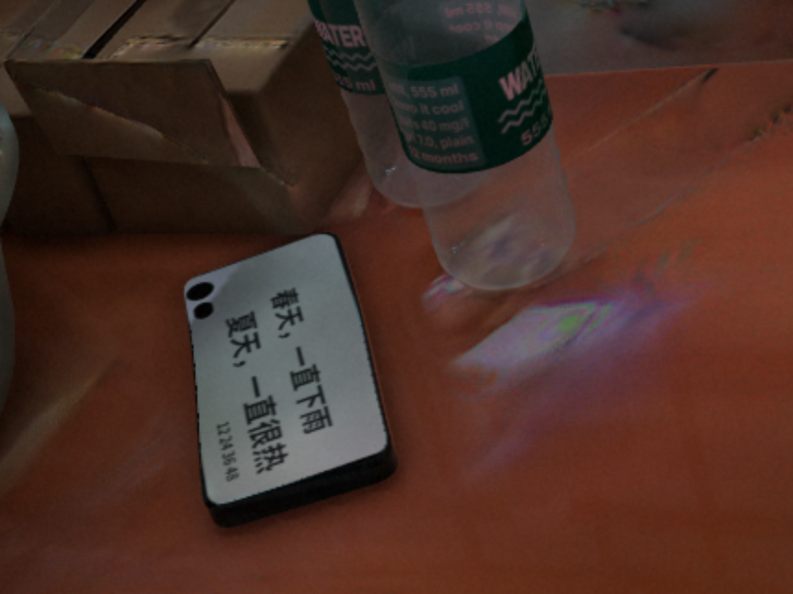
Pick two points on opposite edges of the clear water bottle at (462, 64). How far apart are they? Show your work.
True span ≈ 5.9 cm
Edges: (383, 89), (534, 43)
Span in pixels = √((534 − 383)² + (89 − 43)²) = 158 px
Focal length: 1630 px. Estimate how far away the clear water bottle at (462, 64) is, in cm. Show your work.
Distance from the camera = focal length × true span / span in pixels = 1630 × 5.9 / 158 = 60.9 cm
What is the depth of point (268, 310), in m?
0.683
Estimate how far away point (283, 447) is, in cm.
61.1
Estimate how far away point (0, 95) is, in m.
0.784
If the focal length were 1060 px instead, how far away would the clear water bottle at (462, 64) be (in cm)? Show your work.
Distance from the camera = focal length × true span / span in pixels = 1060 × 5.9 / 158 = 39.6 cm
